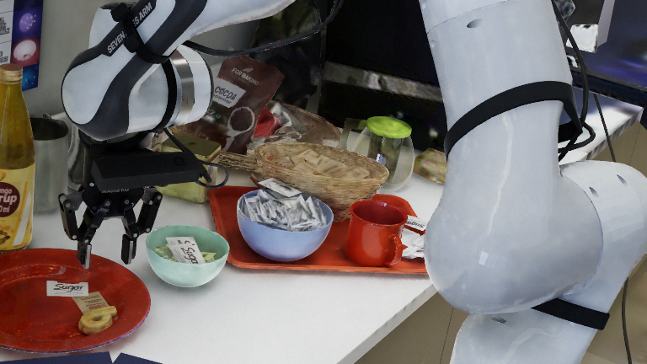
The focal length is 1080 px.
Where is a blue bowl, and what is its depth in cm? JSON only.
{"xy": [276, 231], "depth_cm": 158.8}
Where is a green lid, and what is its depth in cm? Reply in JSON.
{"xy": [400, 131], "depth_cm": 193.2}
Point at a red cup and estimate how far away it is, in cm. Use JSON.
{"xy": [381, 247], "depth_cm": 166.0}
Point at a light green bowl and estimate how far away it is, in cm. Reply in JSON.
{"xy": [218, 247], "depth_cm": 158.7}
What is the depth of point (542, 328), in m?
0.95
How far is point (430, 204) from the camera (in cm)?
194.5
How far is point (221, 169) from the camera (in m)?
1.94
